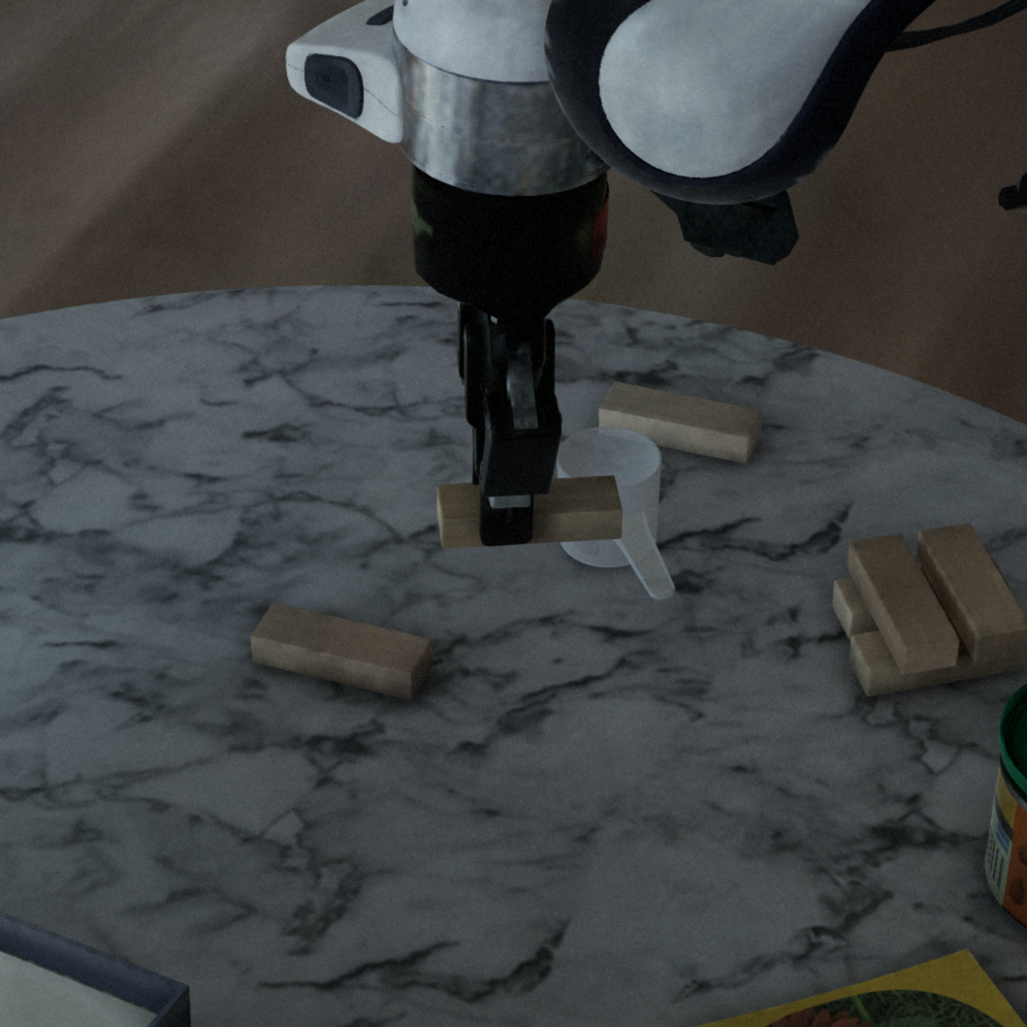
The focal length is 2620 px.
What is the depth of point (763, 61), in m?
0.796
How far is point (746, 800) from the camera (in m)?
1.080
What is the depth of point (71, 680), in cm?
113.0
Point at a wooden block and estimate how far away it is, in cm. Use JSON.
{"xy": [338, 652], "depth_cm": 112.3}
